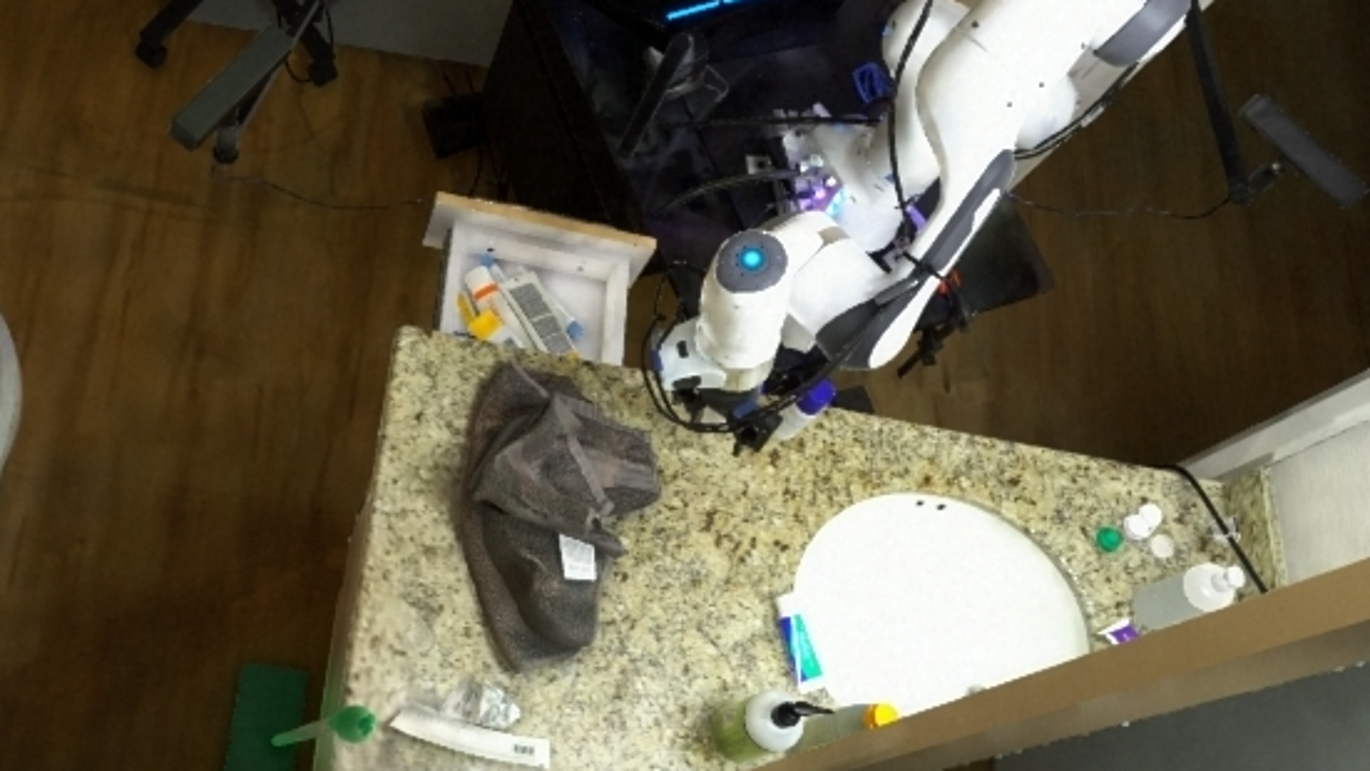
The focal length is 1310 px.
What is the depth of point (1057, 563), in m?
1.737
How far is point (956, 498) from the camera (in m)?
1.730
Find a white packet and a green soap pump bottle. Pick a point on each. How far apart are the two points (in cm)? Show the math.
White packet: pixel (508, 747), depth ≈ 143.6 cm
Green soap pump bottle: pixel (729, 729), depth ≈ 145.8 cm
Gap across the image ≈ 24.6 cm
Depth gap = 145.8 − 143.6 = 2.2 cm
Straight-line distance = √(gap across the image² + depth gap²) = √(24.6² + 2.2²) = 24.7 cm
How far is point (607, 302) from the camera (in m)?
1.815
